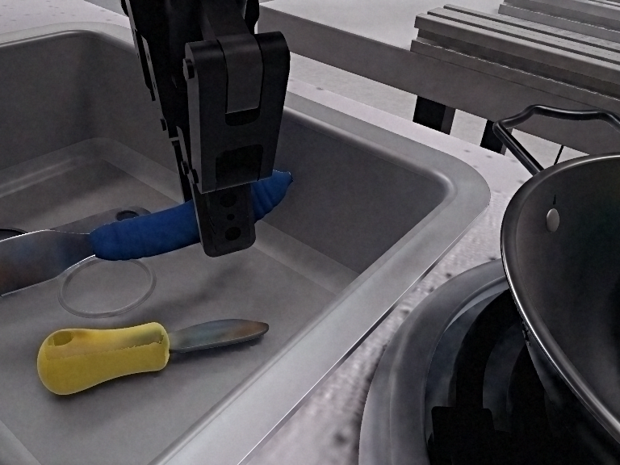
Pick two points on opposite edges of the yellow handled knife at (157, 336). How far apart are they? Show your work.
Actual size ≈ 6.8 cm
Opposite edges: (38, 369), (225, 318)
Apparent size = √((225 − 38)² + (369 − 318)²) = 194 px
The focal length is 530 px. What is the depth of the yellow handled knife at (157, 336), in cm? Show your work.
Distance from the camera = focal length × actual size / apparent size = 530 × 6.8 / 194 = 18.6 cm
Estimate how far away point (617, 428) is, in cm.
5.8
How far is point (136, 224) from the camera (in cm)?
22.0
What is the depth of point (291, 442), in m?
0.109
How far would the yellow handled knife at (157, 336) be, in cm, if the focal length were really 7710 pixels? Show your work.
Distance from the camera = focal length × actual size / apparent size = 7710 × 6.8 / 194 = 270.2 cm
